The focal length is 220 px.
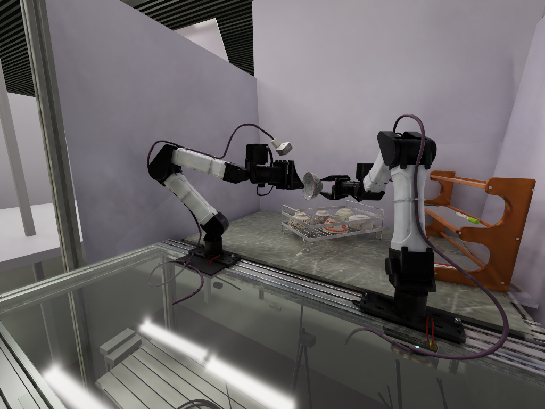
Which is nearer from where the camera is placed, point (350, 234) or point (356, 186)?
point (356, 186)

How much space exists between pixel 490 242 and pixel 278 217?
97.8cm

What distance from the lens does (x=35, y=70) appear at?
1.909 ft

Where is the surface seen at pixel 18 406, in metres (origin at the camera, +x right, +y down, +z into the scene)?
(-0.363, 0.288, 0.316)

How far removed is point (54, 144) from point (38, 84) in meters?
0.153

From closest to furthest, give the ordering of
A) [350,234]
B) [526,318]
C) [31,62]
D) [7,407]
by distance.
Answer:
1. [7,407]
2. [526,318]
3. [31,62]
4. [350,234]

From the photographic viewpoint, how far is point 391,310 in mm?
511

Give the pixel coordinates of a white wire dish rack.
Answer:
(284, 212)

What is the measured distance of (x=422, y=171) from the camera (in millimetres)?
495

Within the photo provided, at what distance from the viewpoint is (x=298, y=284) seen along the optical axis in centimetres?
65.4

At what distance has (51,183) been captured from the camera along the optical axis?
65.0 cm

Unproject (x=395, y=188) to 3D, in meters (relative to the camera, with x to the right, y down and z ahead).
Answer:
(0.297, -0.038, 0.532)

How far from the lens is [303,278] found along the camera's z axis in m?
0.674

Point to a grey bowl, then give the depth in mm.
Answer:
(313, 186), 964 mm

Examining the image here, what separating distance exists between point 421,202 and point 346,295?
0.982 ft

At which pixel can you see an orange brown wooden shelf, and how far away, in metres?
(505,249), 0.606 metres

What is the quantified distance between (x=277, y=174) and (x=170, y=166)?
0.357 metres

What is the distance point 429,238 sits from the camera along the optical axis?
1.059 m

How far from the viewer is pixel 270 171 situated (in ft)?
2.384

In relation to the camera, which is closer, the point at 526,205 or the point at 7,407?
the point at 7,407
